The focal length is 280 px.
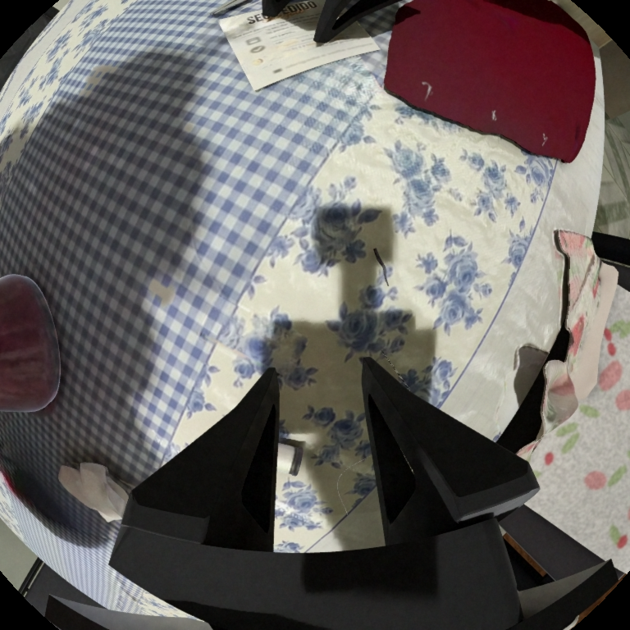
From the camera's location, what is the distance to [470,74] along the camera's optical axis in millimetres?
128

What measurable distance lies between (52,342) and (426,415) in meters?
0.269

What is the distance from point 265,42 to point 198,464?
254mm

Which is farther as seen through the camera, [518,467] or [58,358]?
[58,358]

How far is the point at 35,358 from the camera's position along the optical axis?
0.143 m

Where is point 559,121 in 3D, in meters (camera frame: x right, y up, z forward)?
(0.206, 0.163, 0.129)

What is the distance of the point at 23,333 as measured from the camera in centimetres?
13.4

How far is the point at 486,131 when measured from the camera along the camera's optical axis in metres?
0.142

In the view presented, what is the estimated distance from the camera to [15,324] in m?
0.128

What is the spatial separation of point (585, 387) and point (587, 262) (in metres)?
0.110

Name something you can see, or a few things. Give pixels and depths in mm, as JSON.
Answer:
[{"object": "dark red cloth", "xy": [430, 58], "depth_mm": 128}, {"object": "crumpled white paper napkin", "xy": [101, 495], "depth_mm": 163}]

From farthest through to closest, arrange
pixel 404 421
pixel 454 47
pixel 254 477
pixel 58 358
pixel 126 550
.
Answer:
1. pixel 58 358
2. pixel 454 47
3. pixel 254 477
4. pixel 404 421
5. pixel 126 550

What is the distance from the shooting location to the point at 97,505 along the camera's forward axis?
0.168 meters

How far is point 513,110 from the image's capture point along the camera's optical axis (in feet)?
0.432

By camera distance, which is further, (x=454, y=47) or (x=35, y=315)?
(x=35, y=315)

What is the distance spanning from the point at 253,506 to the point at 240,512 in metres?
0.035

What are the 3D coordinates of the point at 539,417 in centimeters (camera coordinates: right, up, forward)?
(22.6, -10.4, 20.4)

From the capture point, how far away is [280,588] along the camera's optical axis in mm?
28
